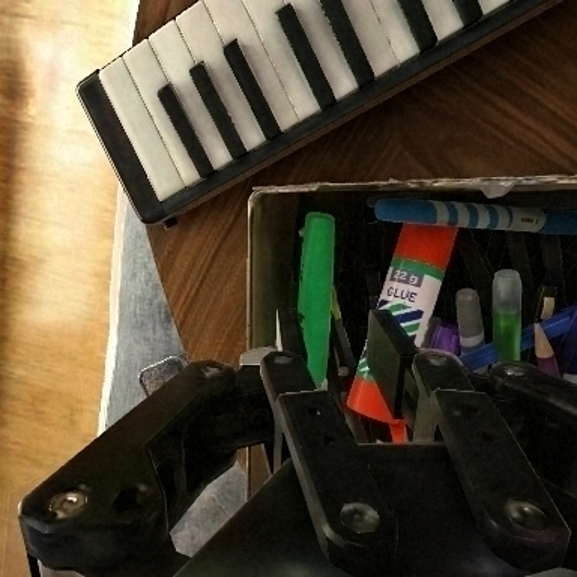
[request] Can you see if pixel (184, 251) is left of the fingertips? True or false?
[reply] true
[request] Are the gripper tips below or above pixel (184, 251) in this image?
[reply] below
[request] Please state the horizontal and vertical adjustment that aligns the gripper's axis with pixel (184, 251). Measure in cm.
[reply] 7.7 cm to the left; 1.1 cm down
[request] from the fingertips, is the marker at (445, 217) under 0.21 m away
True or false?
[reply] true
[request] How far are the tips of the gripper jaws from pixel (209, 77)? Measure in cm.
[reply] 16.7 cm
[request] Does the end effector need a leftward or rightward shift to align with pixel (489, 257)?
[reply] right
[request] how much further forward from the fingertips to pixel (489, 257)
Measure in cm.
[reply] 9.7 cm
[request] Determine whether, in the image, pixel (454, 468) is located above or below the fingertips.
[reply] below
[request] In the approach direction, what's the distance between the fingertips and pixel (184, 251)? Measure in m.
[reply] 0.164 m
